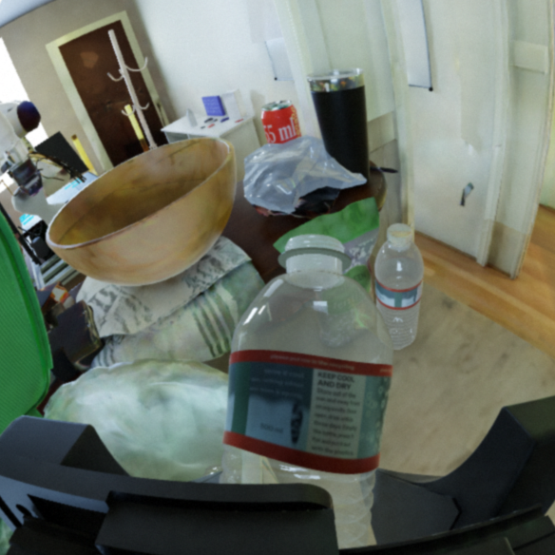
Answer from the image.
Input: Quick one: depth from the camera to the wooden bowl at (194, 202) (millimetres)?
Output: 342 mm.
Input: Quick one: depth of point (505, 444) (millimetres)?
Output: 46 mm.
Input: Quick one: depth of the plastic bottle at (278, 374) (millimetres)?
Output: 116 mm.
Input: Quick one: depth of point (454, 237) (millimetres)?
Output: 1803 mm.
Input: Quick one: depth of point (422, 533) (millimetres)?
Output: 70 mm.
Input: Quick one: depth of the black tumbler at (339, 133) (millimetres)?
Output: 476 mm.
